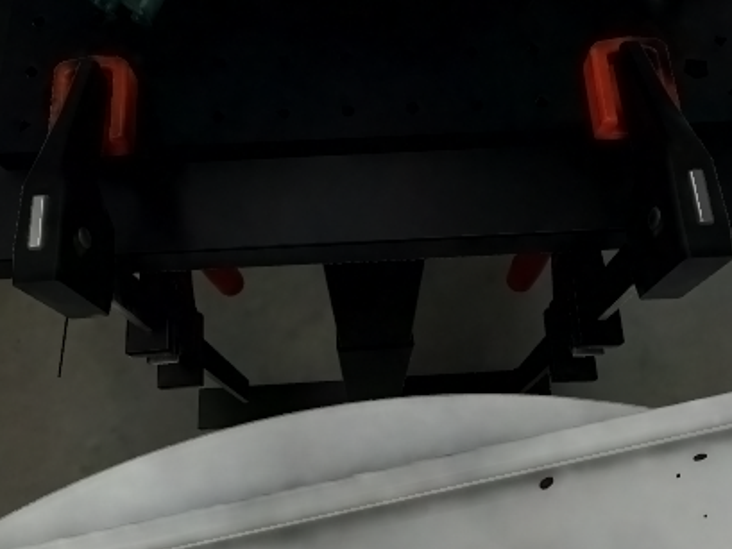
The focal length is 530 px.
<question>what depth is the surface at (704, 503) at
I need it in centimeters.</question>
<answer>21.6cm.</answer>
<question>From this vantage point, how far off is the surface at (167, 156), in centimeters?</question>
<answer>22.1cm.</answer>
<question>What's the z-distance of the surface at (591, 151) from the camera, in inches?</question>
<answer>8.8in.</answer>
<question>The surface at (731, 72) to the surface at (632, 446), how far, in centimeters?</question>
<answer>15.4cm.</answer>
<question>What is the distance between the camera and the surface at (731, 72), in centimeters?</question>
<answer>22.6cm.</answer>
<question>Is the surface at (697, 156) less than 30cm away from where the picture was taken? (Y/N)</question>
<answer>Y.</answer>
